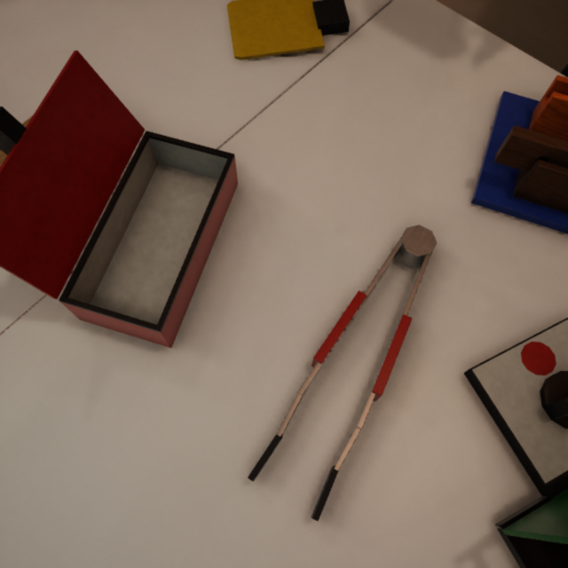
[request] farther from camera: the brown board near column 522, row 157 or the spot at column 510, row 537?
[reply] the brown board near column 522, row 157
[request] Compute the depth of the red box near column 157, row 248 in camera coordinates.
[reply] 31.6 centimeters
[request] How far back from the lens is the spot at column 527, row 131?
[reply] 29.4 centimeters
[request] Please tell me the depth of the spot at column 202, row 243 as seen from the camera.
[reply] 29.6 centimeters
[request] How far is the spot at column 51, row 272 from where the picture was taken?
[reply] 26.5 centimeters
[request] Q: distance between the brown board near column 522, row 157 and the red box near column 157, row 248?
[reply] 22.8 centimeters
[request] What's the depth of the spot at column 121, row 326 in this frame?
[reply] 28.1 centimeters
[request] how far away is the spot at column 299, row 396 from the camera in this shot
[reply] 26.9 centimeters
